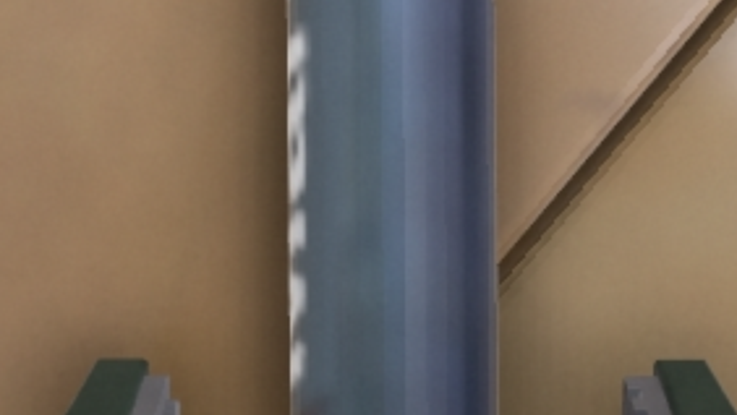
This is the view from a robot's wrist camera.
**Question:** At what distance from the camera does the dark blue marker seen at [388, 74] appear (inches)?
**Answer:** Approx. 5.4 in.

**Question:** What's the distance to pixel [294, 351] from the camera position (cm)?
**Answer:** Approx. 14.4 cm.

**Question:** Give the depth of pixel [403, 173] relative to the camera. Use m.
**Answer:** Approx. 0.136 m.

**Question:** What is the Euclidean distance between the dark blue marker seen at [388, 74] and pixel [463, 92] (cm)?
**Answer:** Approx. 0.7 cm.

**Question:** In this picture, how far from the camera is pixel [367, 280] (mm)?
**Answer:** Approx. 137 mm.

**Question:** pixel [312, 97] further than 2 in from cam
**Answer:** Yes.

